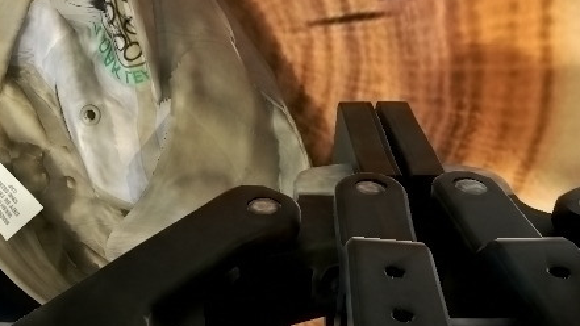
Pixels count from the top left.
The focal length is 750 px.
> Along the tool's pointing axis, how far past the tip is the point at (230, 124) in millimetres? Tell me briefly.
Approx. 74 millimetres.
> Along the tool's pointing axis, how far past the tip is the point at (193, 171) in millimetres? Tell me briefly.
Approx. 61 millimetres.
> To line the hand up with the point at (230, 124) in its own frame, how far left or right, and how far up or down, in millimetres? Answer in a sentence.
Move the gripper 30 millimetres to the left and 30 millimetres down.
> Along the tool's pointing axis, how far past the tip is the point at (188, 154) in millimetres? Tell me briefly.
Approx. 61 millimetres.
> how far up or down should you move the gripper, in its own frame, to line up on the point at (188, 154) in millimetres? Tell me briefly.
Target offset 35 millimetres down.
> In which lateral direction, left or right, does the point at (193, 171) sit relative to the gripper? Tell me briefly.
My answer: left.
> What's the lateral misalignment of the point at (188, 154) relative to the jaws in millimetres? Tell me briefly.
Approximately 44 millimetres to the left.
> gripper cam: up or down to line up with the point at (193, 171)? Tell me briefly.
Move the hand down.
